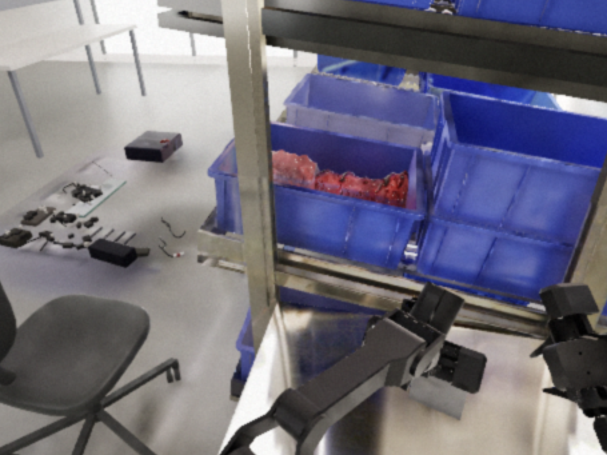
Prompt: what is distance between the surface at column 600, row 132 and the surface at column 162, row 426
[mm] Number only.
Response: 1639

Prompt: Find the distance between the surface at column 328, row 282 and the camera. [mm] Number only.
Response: 1046

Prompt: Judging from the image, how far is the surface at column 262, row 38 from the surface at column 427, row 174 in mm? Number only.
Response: 558

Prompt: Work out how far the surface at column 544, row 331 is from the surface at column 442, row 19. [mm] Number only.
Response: 688

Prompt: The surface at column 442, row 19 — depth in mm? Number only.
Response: 735

